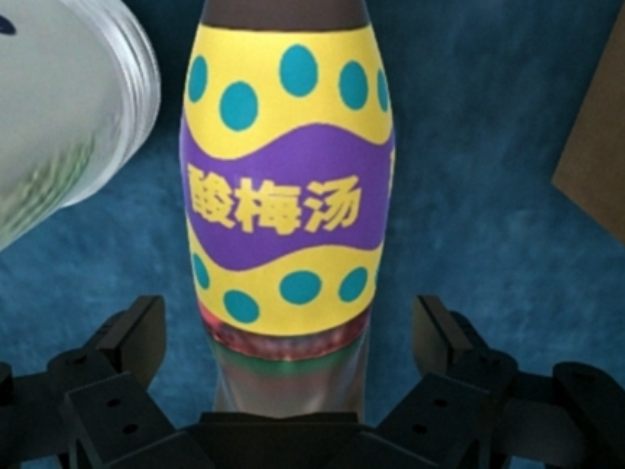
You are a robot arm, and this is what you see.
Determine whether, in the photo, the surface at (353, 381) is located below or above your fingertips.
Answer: The surface at (353, 381) appears below the fingertips in the photo.
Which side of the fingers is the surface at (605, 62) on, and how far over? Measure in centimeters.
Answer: Roughly 10.9 cm right.
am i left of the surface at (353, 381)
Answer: yes
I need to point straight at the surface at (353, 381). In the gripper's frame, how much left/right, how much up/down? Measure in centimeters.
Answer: It's 2.3 cm right and 2.8 cm down in the gripper's frame.
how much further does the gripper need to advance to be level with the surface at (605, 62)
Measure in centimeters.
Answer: Looks like 1.7 cm.
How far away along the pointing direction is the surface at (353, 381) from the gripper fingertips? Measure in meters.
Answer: Close to 0.007 m.
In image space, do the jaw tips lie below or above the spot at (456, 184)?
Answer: In the picture, the jaw tips are below the spot at (456, 184).
